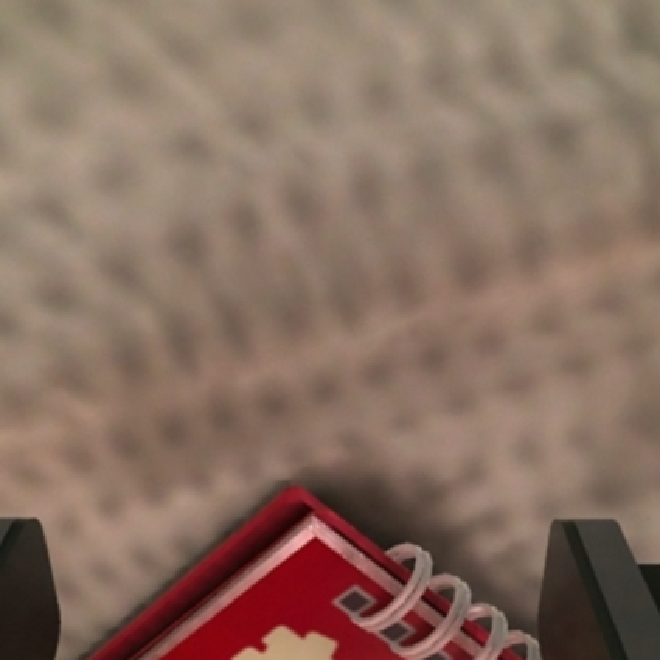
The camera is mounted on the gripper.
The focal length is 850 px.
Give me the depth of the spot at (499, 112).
9.7 cm.

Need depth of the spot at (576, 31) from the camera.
9.3 cm.

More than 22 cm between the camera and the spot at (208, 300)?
No.

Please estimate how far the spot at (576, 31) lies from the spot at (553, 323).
3.6 cm.

